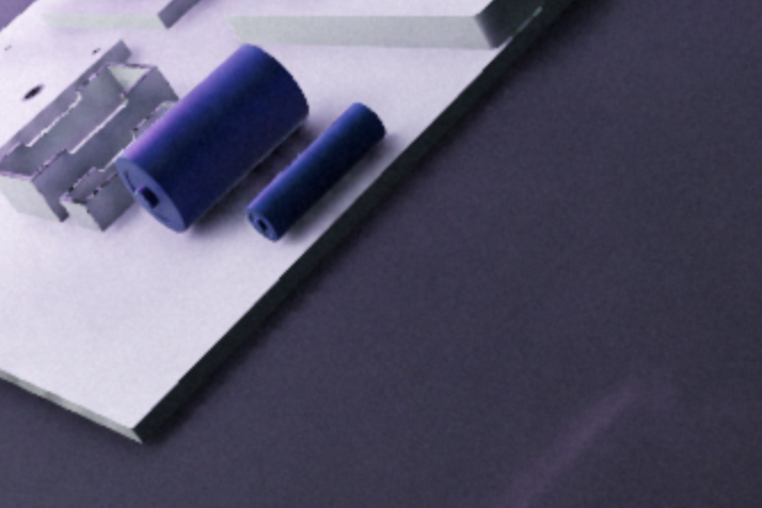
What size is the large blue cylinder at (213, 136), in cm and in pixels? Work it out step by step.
Physical size: about 6.4 cm
Endpoints: (139, 204), (286, 71)
Size in the image = sqrt((286 - 139)^2 + (204 - 71)^2) = 198 px
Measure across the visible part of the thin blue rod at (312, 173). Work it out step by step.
Physical size: about 5.2 cm
Endpoints: (256, 229), (375, 113)
Size in the image = sqrt((375 - 256)^2 + (229 - 113)^2) = 166 px
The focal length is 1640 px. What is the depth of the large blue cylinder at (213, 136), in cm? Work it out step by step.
Distance from the camera = focal length * physical size / size in the image = 1640 * 6.4 / 198 = 53.0 cm
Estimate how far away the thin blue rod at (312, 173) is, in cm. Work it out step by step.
Distance from the camera = focal length * physical size / size in the image = 1640 * 5.2 / 166 = 51.4 cm
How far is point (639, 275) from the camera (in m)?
0.390
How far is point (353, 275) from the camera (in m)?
0.464
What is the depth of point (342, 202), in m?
0.488
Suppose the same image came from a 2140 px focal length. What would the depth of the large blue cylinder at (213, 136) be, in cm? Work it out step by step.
Distance from the camera = focal length * physical size / size in the image = 2140 * 6.4 / 198 = 69.2 cm
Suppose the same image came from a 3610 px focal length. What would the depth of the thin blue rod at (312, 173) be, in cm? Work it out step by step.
Distance from the camera = focal length * physical size / size in the image = 3610 * 5.2 / 166 = 113.1 cm
